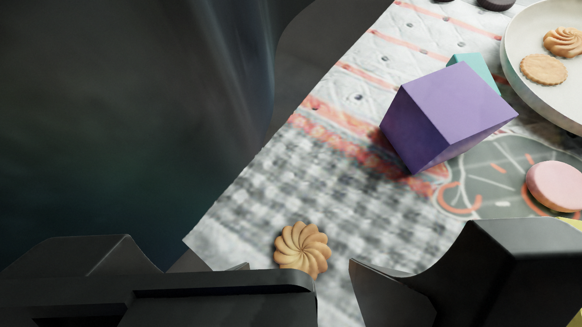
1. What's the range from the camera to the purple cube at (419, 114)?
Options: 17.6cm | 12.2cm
17.6cm
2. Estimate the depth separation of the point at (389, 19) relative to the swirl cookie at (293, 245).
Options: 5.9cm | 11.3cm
11.3cm
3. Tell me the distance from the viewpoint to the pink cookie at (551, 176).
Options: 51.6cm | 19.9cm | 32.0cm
19.9cm
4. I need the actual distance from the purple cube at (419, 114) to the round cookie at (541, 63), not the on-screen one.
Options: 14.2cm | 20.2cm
20.2cm
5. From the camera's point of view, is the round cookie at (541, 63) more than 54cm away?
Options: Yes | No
No
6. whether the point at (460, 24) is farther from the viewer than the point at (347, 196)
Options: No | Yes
Yes
